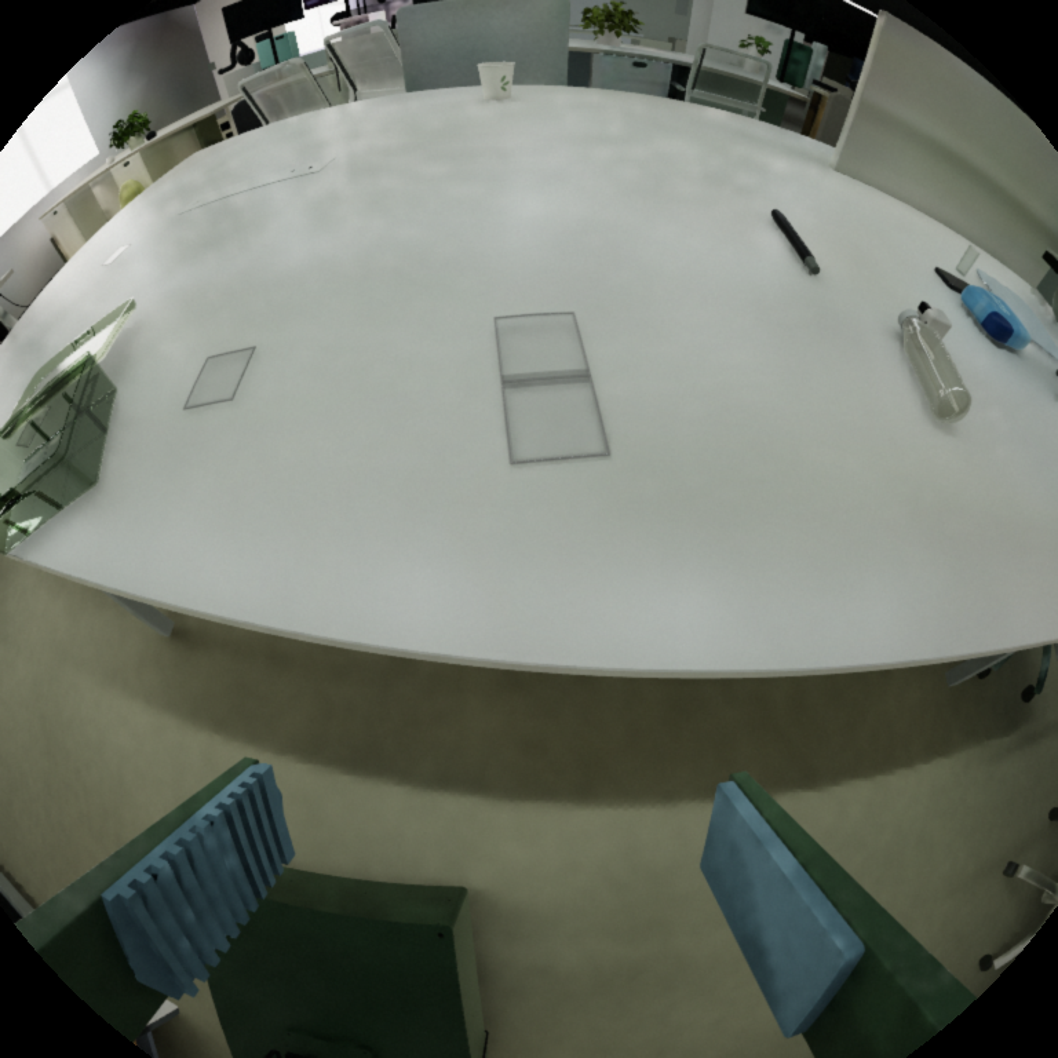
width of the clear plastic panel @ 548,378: 5.1 cm
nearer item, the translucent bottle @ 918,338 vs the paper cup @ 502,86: the translucent bottle
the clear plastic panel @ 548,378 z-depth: 23.5 cm
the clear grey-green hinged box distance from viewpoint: 22.2 cm
